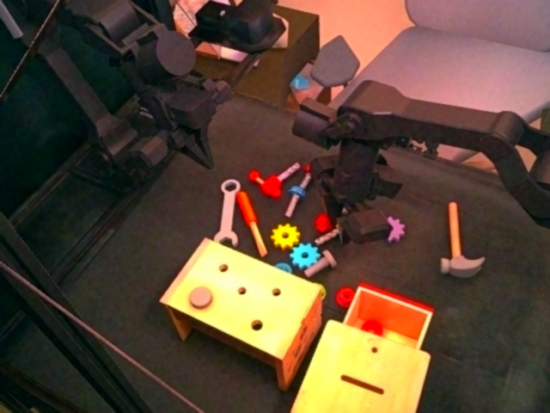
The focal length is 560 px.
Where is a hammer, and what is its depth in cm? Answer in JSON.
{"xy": [460, 261], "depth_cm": 94.2}
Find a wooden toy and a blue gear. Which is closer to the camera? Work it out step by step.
Wooden toy: pixel (277, 308), depth ≈ 80.3 cm
Blue gear: pixel (296, 259), depth ≈ 99.2 cm
Depths: 80.3 < 99.2
Closer to the camera: wooden toy
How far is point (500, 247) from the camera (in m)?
0.98
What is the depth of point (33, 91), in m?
1.12
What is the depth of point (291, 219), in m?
1.06
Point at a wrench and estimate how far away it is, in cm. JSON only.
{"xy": [225, 221], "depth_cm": 105.6}
